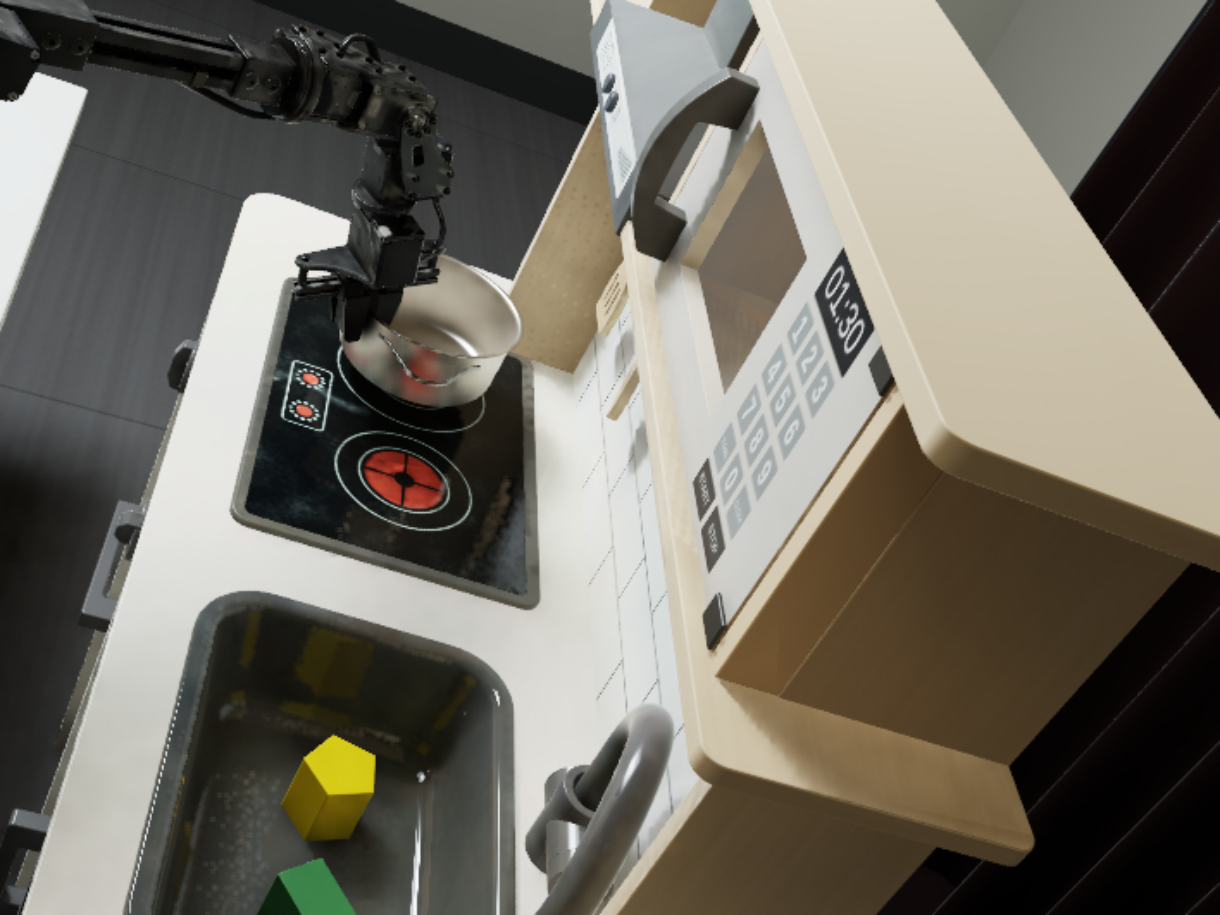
From the image, the width of the yellow block near column 326, row 810 is estimated at 1.6 inches.
Looking at the tap spout and the yellow block near column 326, row 810, the one further back is the yellow block.
